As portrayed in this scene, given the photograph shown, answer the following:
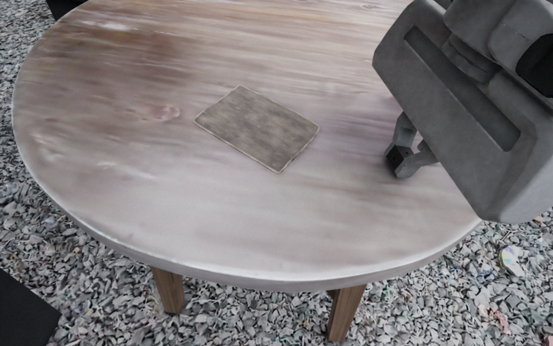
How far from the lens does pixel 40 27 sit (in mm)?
1562

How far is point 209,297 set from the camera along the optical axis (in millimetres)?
767

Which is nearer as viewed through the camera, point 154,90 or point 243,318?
point 154,90

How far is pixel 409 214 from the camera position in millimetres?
288

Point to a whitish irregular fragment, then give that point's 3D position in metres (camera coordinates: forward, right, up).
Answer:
[507,255], at (0.848, 0.577, -0.205)

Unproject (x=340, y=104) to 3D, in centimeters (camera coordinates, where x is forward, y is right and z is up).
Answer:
(37.5, 7.1, 7.6)

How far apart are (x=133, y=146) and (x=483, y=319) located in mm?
821

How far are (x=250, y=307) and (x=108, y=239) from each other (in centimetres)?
55.1

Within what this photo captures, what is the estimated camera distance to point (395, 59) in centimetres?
30.6

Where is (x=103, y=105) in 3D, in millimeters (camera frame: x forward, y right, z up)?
(358, -181, 71)

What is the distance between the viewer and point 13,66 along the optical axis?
4.414ft

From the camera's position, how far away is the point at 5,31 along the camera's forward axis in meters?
1.524

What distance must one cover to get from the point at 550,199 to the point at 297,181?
177 millimetres

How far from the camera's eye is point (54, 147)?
31.9cm

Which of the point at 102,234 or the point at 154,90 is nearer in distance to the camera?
the point at 102,234

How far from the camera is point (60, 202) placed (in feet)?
0.929

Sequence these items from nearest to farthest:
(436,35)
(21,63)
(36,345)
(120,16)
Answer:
(436,35) < (120,16) < (36,345) < (21,63)
